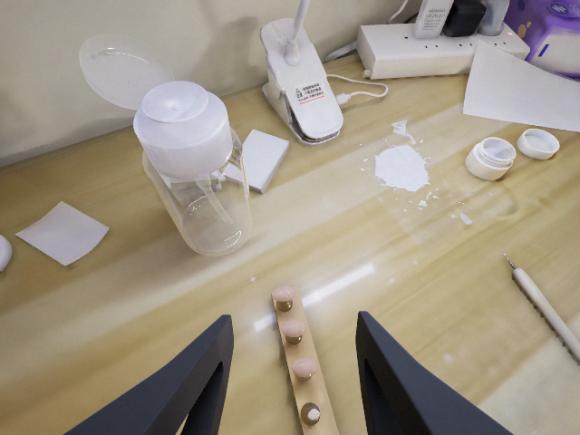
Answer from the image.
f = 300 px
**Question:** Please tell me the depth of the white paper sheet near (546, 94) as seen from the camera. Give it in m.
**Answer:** roughly 0.348 metres

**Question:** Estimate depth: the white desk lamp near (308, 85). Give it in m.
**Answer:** roughly 0.290 metres

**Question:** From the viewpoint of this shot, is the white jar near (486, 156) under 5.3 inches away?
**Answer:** no

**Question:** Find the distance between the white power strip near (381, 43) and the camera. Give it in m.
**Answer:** roughly 0.349 metres

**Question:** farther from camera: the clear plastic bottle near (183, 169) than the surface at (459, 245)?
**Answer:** no

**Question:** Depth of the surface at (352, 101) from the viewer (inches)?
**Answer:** roughly 13.3 inches

